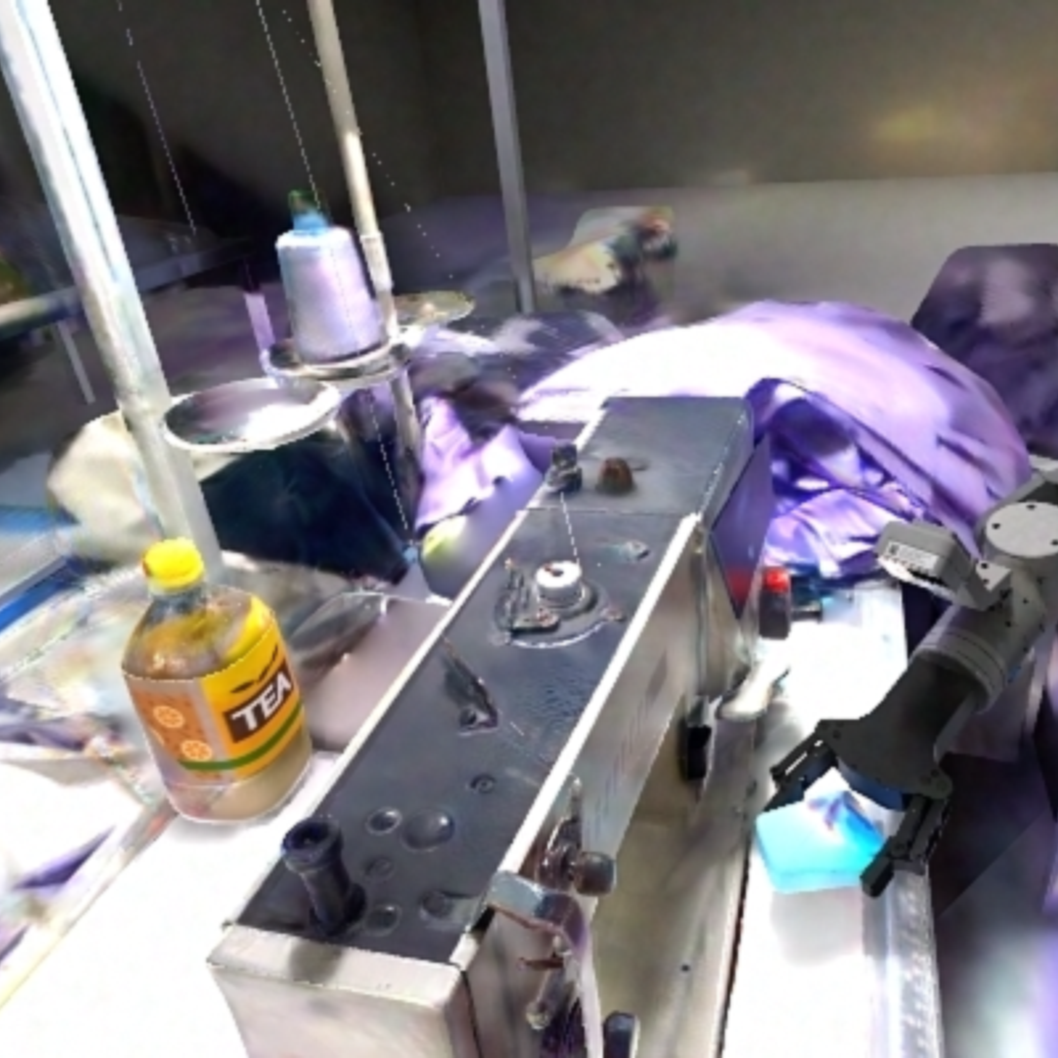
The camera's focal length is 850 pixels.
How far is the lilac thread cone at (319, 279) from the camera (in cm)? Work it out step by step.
Physical size ≈ 6.8 cm
Endpoints: (283, 286), (369, 270)
Apparent size = sqrt((369 - 283)^2 + (286 - 270)^2) = 87 px
Depth = focal length * physical size / apparent size = 850 * 6.8 / 87 = 66.4 cm
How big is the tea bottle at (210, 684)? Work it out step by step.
Physical size ≈ 16.9 cm
Endpoints: (180, 592), (256, 819)
Apparent size = sqrt((256 - 180)^2 + (819 - 592)^2) = 239 px
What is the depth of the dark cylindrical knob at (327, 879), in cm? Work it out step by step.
Physical size ≈ 3.7 cm
Endpoints: (302, 820), (349, 930)
Apparent size = sqrt((349 - 302)^2 + (930 - 820)^2) = 120 px
Depth = focal length * physical size / apparent size = 850 * 3.7 / 120 = 26.2 cm
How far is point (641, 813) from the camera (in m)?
0.57
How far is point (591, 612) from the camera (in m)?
0.40
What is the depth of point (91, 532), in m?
1.00
